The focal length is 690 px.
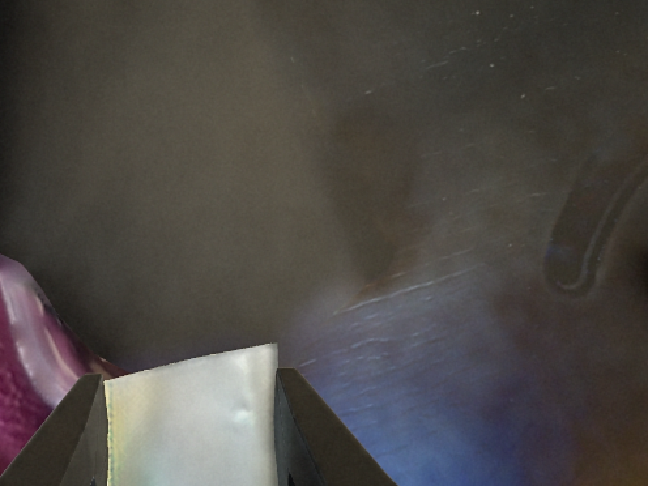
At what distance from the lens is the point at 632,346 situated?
224 mm

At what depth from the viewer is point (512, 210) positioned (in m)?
0.226

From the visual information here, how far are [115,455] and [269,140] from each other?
0.426 feet

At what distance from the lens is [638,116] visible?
240 mm

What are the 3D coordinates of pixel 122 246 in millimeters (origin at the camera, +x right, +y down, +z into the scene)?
(-62, 1, 202)

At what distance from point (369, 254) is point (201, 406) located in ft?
0.370

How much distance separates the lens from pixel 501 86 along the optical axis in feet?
0.769

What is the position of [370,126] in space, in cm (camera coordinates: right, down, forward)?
(1.4, -3.8, 22.4)

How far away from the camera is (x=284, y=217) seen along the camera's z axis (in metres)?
0.213

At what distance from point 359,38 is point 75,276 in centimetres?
12.0

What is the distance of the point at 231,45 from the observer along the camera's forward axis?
0.725ft

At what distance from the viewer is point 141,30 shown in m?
0.217

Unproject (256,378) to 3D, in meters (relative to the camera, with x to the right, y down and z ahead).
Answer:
(-0.011, 0.021, 0.111)

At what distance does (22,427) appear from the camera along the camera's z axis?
140mm

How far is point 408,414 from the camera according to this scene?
20.9 cm
